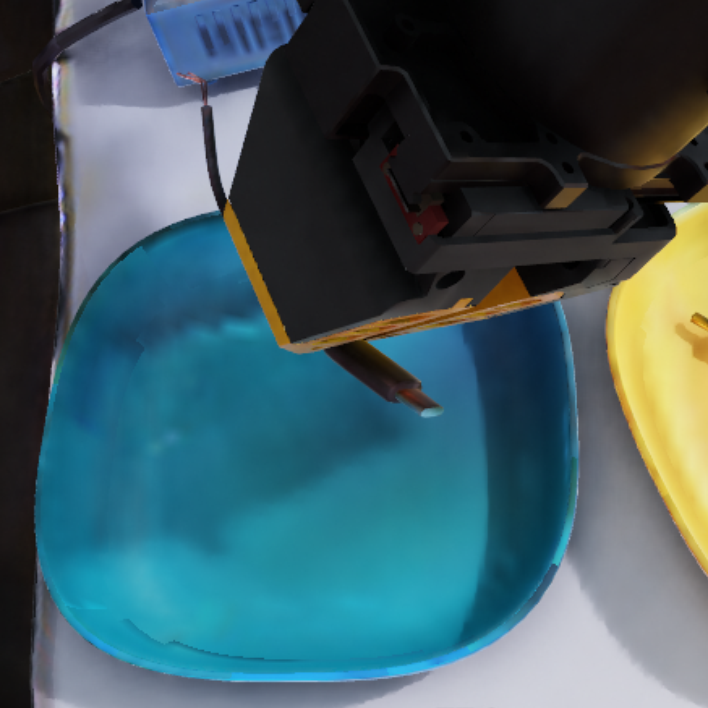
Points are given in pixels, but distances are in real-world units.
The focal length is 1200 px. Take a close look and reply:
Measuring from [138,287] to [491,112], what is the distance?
0.185m

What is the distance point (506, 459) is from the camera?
339 mm

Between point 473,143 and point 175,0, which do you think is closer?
point 473,143

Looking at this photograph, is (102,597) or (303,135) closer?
(303,135)

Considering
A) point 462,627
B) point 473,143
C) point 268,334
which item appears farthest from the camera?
point 268,334

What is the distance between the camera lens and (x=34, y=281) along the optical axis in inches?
32.61

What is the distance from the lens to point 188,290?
0.372 metres

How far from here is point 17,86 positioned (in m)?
0.774

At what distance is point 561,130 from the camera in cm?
20.1

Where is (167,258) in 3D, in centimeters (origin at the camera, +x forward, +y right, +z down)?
(36.5, -5.6, -2.9)

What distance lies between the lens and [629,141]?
0.665 feet

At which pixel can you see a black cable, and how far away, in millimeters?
(110, 10), 416 millimeters

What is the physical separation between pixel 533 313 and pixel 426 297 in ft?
0.421

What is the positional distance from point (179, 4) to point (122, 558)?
175 mm

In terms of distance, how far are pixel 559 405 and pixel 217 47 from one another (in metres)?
0.171

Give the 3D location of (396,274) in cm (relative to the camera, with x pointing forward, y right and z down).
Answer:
(22.1, 0.8, -1.5)

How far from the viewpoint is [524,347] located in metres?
0.349

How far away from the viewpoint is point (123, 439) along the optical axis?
356 mm
